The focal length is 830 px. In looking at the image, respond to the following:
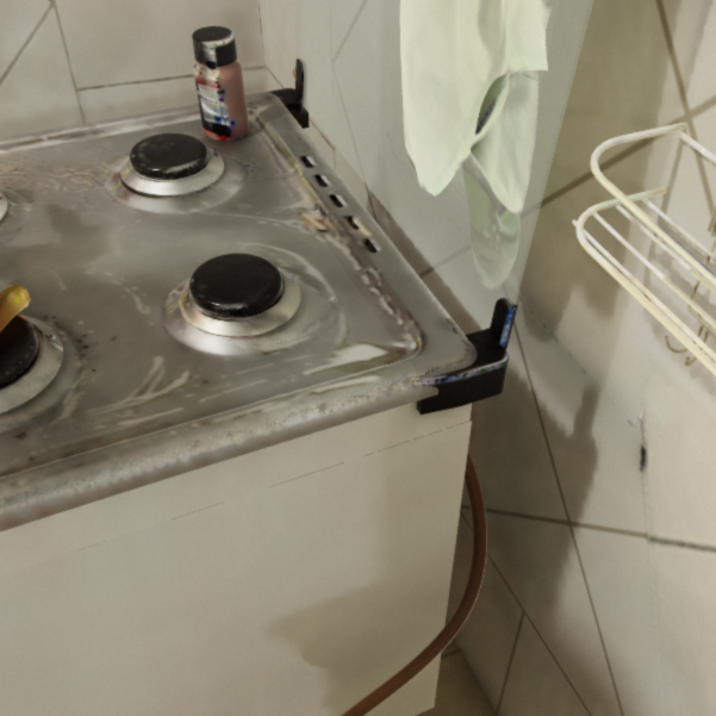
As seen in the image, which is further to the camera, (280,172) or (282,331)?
(280,172)

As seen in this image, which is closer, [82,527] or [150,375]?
[82,527]

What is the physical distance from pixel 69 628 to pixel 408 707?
0.554m

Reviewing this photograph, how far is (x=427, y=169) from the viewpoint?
0.720 m

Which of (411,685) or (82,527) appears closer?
(82,527)

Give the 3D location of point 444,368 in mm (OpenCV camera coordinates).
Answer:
(70, 9, 670)

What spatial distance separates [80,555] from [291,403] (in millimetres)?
199

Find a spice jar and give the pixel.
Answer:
[226, 123]

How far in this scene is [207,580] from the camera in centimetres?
72.6

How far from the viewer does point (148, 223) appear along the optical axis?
0.834m

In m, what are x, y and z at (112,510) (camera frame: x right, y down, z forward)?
(-0.182, 0.114, 0.625)

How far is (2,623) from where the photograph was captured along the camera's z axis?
25.77 inches

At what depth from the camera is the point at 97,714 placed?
0.788 metres

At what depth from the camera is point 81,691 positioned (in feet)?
2.476

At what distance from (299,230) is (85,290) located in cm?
20.5

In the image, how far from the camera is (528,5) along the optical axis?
21.40 inches

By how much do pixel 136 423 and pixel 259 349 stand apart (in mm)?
118

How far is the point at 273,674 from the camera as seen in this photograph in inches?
34.60
